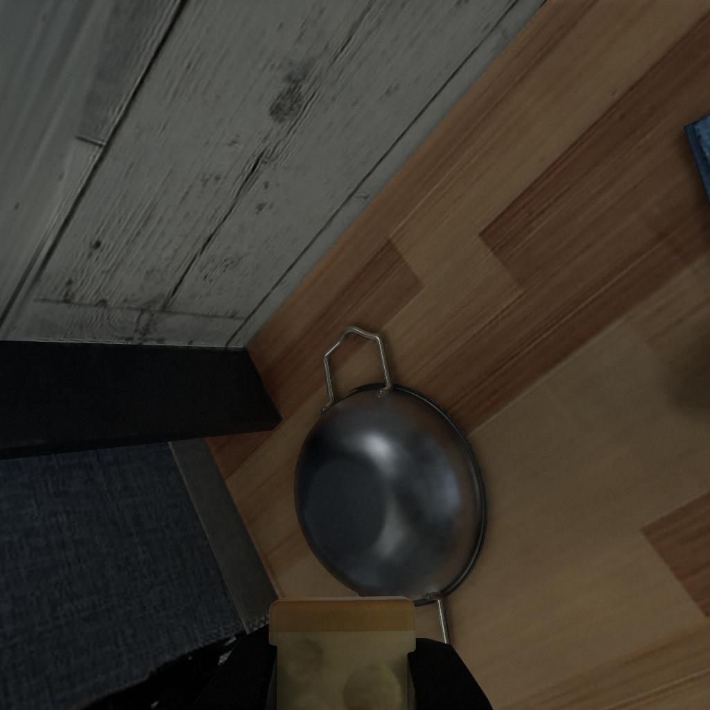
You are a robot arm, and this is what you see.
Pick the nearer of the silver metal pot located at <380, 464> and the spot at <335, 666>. The spot at <335, 666>.
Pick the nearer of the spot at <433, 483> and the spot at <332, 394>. The spot at <433, 483>.
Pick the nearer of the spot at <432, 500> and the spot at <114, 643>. The spot at <432, 500>.
